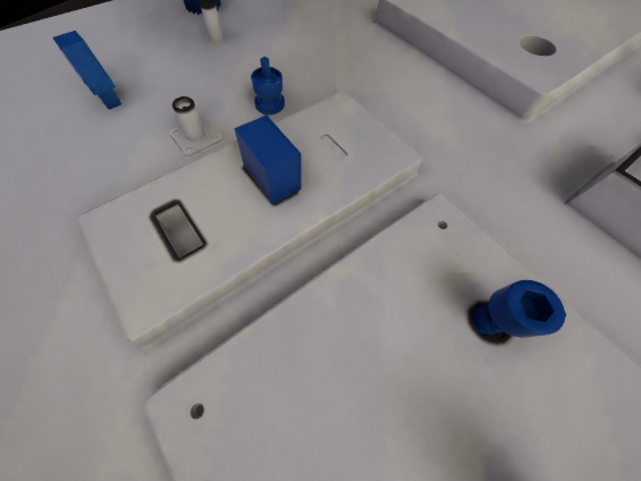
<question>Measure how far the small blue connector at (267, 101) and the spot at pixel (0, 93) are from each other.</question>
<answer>0.129 m</answer>
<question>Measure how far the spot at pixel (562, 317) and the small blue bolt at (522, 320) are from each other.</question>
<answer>0.009 m</answer>
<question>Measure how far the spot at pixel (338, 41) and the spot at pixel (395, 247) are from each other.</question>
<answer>0.136 m</answer>
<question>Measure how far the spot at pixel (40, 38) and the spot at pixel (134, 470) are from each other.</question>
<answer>0.217 m</answer>
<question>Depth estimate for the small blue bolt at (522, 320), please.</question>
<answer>0.064 m</answer>
